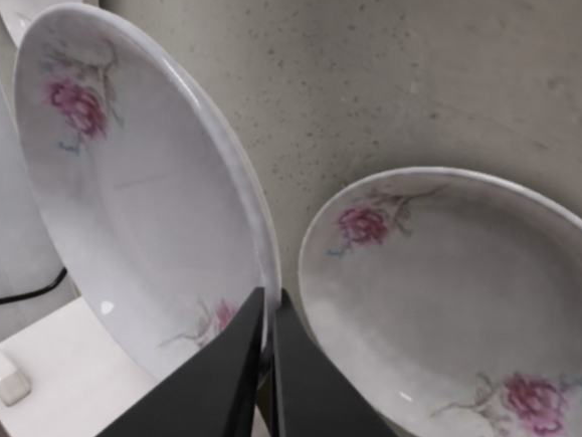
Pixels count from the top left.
Question: So is point 392,368 further from the camera than 500 mm, would you say?
Answer: no

Question: Quick one: how much further out is point 35,385 than point 147,37?
Answer: 145 mm

Question: is point 454,344 more distant from the lens than point 551,300
Answer: yes

